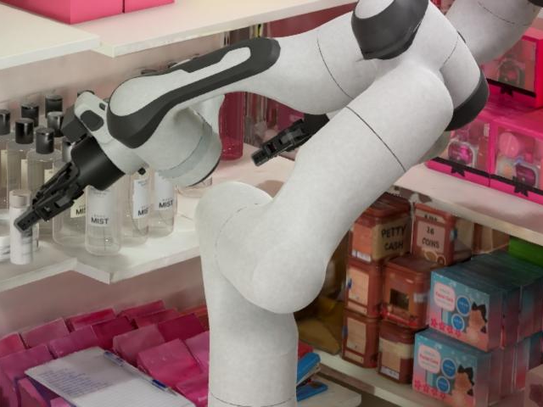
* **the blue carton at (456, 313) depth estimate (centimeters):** 363
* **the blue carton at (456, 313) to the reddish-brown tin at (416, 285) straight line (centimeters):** 8
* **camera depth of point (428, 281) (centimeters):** 367
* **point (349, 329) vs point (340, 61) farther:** point (349, 329)
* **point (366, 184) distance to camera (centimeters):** 261
